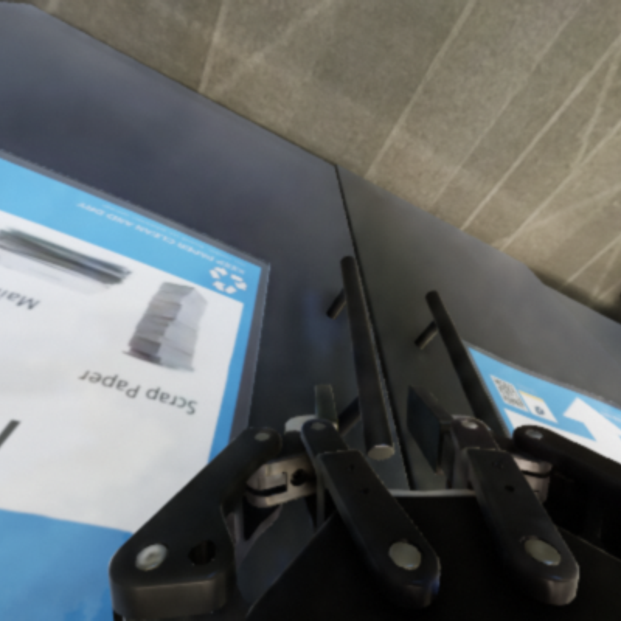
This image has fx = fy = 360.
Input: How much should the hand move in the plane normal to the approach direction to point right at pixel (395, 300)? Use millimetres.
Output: You'd move 56 millimetres right and 23 millimetres up.
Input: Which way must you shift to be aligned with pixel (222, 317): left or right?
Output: Left, as far as I can tell.
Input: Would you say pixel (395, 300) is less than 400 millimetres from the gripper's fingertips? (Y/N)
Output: Y
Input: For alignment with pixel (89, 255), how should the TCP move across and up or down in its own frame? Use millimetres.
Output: Move 142 millimetres left and 68 millimetres up.
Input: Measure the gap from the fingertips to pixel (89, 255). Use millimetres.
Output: About 162 millimetres from pixel (89, 255).
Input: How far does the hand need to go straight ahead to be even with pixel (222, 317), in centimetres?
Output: Approx. 4.2 centimetres.
